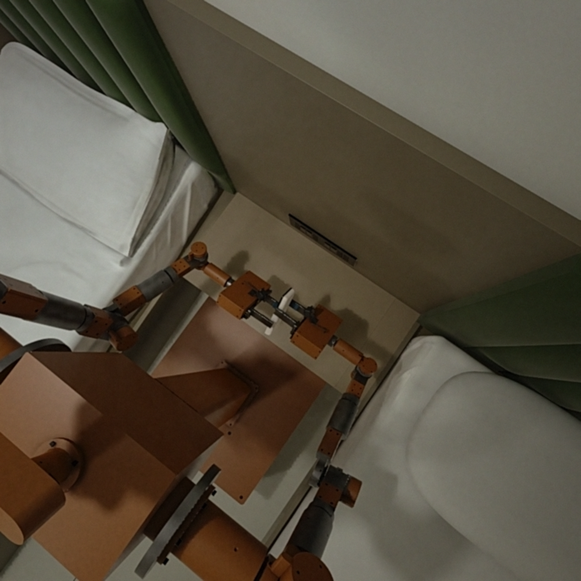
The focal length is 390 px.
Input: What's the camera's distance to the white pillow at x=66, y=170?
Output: 1201mm
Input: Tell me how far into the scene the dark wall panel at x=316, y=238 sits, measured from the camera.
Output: 1285mm
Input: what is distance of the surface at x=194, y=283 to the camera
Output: 1410mm
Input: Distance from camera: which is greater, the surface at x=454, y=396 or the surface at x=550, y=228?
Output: the surface at x=454, y=396
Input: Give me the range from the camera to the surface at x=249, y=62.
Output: 627mm
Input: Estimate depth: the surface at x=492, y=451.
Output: 967mm
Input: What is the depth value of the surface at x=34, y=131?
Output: 1216mm
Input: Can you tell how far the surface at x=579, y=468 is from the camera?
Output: 947mm
